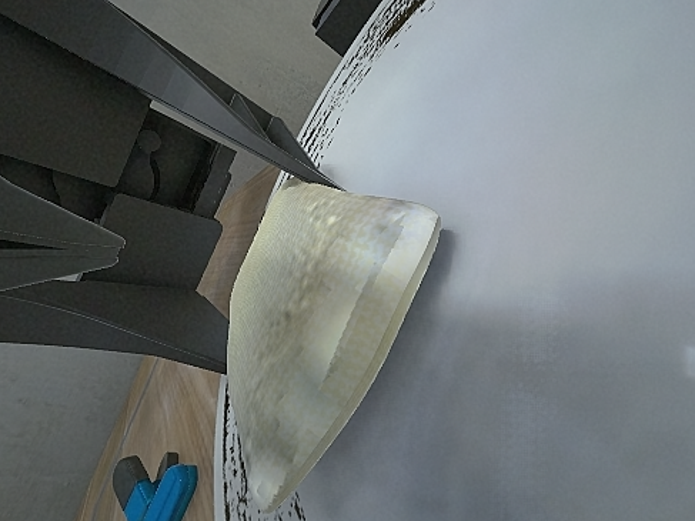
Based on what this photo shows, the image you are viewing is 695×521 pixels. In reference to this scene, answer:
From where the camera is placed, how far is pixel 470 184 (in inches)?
3.40

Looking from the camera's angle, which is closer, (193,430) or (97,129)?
(97,129)

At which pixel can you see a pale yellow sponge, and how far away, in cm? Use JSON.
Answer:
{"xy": [340, 251], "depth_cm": 8.2}

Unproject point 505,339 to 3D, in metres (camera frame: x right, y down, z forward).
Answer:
(0.034, 0.016, 0.065)

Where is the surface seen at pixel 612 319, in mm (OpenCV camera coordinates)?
(45, 10, 51)

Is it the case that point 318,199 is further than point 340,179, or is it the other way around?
point 340,179

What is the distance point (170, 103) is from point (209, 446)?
0.187m

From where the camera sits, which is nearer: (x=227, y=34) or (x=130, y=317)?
(x=130, y=317)

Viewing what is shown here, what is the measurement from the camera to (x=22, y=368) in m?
0.608

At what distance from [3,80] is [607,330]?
17.3 centimetres

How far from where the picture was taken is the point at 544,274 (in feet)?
0.203

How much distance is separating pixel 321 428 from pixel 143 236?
0.124 meters

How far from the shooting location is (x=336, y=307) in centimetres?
7.9

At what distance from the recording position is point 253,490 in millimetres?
79

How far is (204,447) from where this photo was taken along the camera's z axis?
200 mm

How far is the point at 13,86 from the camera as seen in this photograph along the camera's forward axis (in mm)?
101

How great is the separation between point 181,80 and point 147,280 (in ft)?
0.320

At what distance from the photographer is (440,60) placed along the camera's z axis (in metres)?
0.121
